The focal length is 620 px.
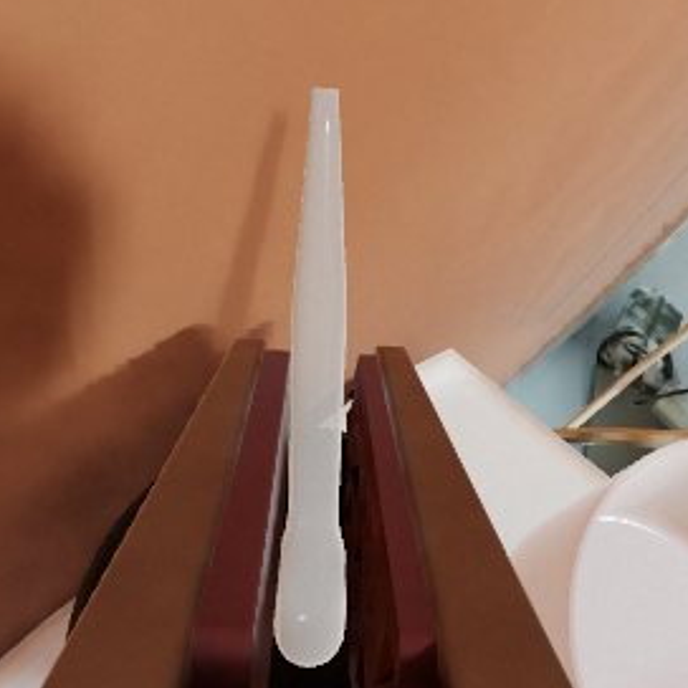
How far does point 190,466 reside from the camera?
4.5 cm

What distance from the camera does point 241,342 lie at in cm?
6.9

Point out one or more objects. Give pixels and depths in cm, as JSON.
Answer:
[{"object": "white tapered stick", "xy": [312, 332], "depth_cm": 6.6}]

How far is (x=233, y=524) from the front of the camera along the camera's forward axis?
4.0cm

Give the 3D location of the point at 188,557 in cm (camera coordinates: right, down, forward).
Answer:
(-0.9, 1.3, 3.6)

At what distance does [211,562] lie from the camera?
36mm

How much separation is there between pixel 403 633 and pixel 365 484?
1.8 cm

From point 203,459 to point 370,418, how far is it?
1.6 centimetres

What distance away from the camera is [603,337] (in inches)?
38.98

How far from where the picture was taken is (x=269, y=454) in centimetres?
4.9

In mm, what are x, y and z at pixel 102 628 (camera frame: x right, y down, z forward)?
(-12, 14, 30)

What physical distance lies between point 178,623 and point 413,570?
14 millimetres

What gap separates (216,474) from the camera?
0.145 ft

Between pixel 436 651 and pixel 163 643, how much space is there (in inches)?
0.54

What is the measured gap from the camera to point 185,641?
0.099 ft
